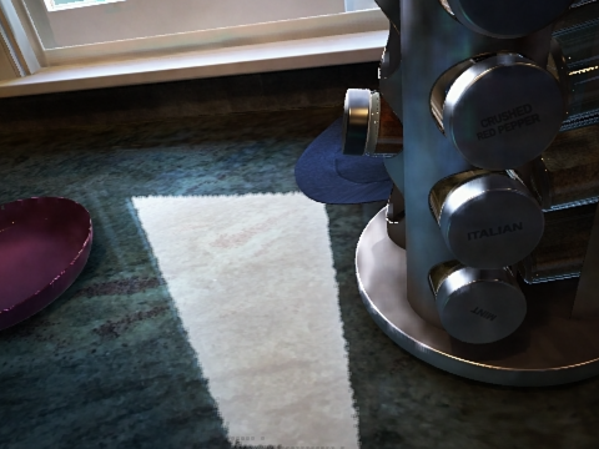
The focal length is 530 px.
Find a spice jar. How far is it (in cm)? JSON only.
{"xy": [481, 205], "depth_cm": 24.0}
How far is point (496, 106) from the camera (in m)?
0.210
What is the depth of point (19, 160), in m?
0.711
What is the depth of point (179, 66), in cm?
65.0
